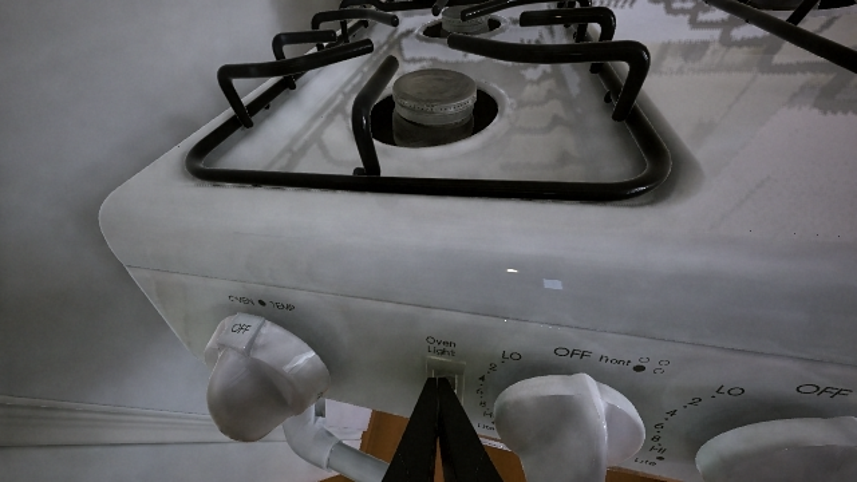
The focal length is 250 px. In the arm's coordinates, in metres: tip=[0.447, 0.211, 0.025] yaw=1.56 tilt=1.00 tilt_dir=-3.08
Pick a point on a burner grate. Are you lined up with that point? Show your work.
Burner grate: pixel (600, 55)
Where the gripper would land if lowered straight down: (437, 387)
Error right in the picture ≈ 0.074 m
Error up in the picture ≈ 0.102 m
Picture right, in the arm's axes = (cos(yaw), sin(yaw)) = (cos(1.56), sin(1.56)) = (0.011, 1.000)
Picture up, in the arm's axes = (-sin(yaw), cos(yaw)) = (-1.000, 0.011)
Move = error right · picture right + error up · picture up = 0.074 · (0.011, 1.000) + 0.102 · (-1.000, 0.011) = (-0.101, 0.075) m
Target = tip + move = (0.447, 0.211) + (-0.101, 0.075) = (0.346, 0.286) m
Distance to move = √((-0.101)² + 0.075²) = 0.126 m
Lined up (within 0.02 m)? 0.126 ≥ 0.02, so no
